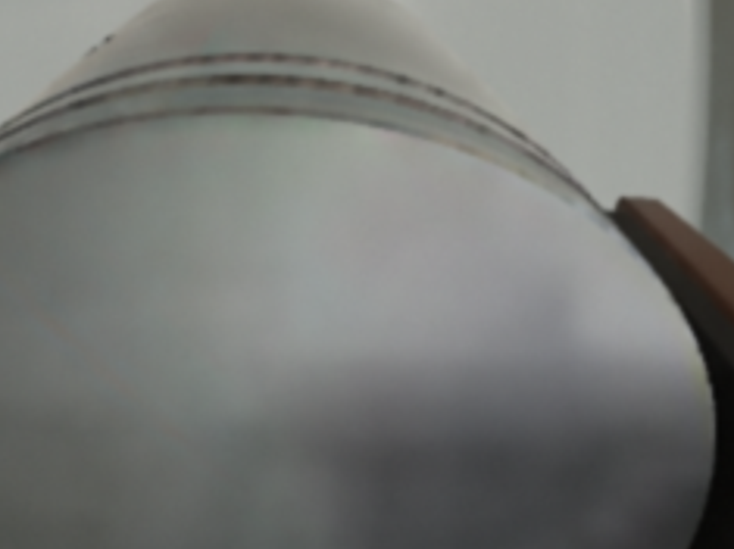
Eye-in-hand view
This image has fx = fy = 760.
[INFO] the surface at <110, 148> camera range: 29 mm
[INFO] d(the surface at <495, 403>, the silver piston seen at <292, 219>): 13 mm
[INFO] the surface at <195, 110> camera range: 29 mm
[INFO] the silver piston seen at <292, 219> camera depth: 31 mm
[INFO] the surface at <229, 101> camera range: 29 mm
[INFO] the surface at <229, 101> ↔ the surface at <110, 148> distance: 5 mm
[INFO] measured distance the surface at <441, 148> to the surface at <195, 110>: 10 mm
